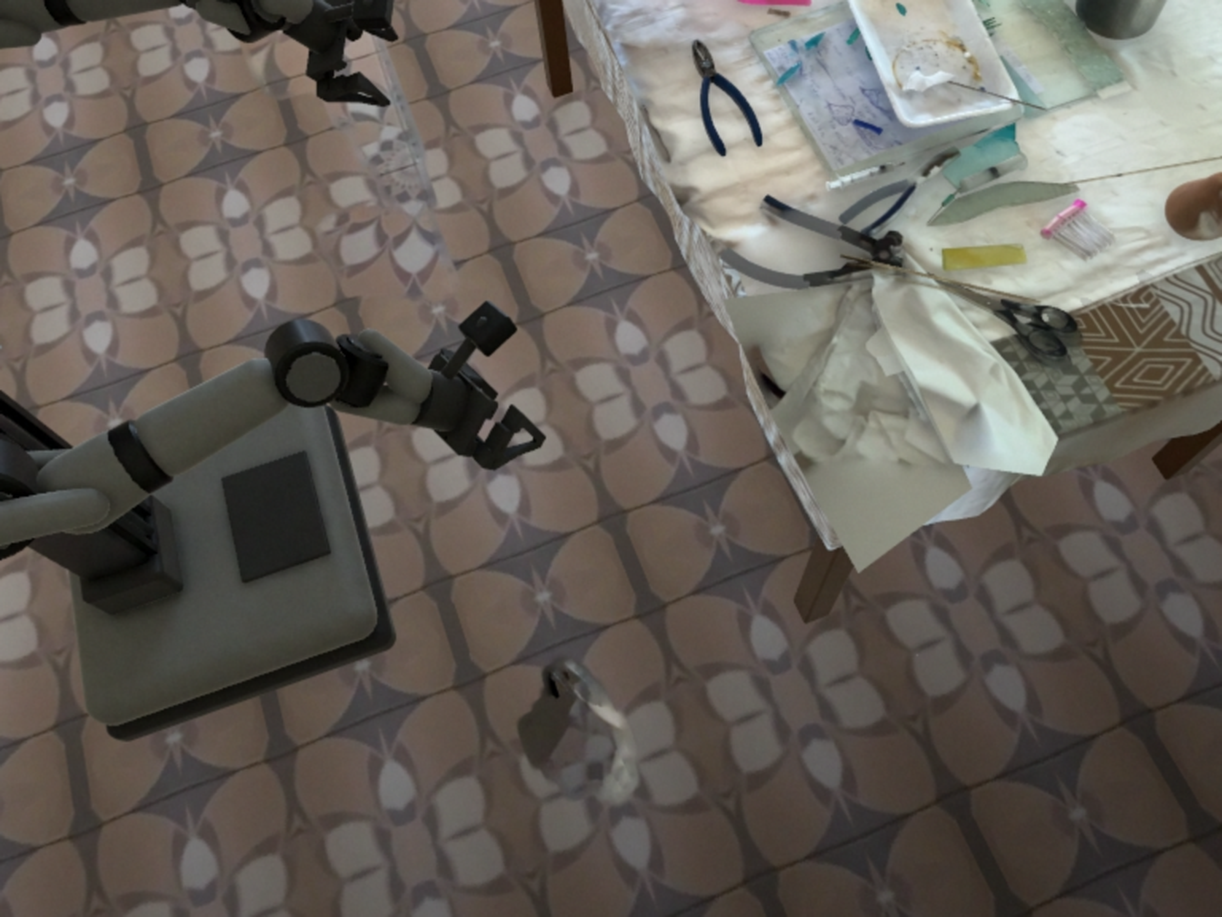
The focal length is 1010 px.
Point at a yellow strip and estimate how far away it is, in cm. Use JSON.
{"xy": [968, 260], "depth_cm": 115.2}
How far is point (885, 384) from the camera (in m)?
1.093
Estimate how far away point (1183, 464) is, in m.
1.770
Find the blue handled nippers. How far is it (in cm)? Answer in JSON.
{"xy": [743, 105], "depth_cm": 125.2}
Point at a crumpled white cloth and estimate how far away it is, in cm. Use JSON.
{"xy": [875, 441], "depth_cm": 106.2}
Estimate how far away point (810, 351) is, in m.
1.112
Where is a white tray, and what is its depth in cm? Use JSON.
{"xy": [944, 35], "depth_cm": 128.9}
